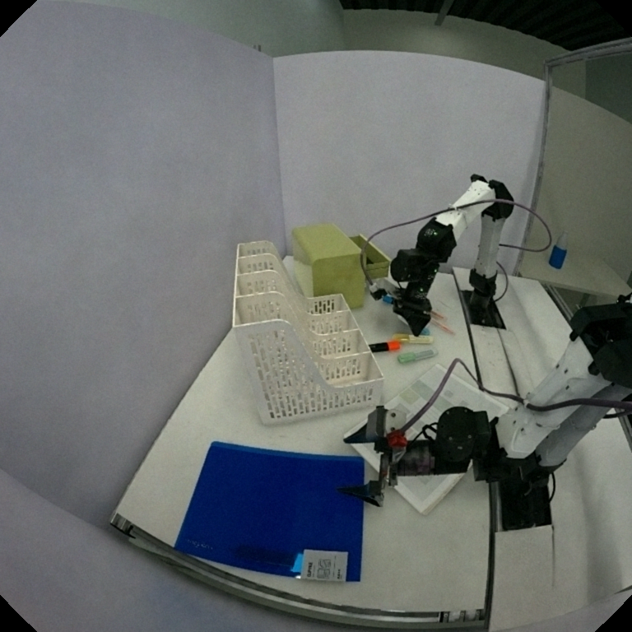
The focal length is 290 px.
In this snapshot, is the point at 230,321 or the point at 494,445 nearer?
the point at 494,445

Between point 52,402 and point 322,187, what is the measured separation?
1094mm

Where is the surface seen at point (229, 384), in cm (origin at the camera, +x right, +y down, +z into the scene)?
(-21.4, 17.0, 68.2)

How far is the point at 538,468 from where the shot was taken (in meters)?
0.314

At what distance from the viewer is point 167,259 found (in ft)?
1.835

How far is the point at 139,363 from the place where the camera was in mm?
509

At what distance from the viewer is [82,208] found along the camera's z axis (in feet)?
1.082

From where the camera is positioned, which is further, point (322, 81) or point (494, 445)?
point (322, 81)

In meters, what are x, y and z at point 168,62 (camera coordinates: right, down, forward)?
(-0.308, -0.527, 0.384)

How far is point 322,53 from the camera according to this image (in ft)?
2.420

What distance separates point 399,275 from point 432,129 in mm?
654

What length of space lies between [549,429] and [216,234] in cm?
81.4

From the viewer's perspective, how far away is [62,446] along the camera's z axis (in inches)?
12.32

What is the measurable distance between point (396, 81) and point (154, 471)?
132.7 centimetres

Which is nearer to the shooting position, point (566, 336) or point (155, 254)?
point (155, 254)

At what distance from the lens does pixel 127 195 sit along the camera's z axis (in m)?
0.415

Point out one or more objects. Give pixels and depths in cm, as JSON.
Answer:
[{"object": "blue folder", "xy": [237, 499], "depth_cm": 44.3}, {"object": "white file rack", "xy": [248, 322], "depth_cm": 51.6}]

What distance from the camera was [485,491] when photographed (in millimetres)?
423
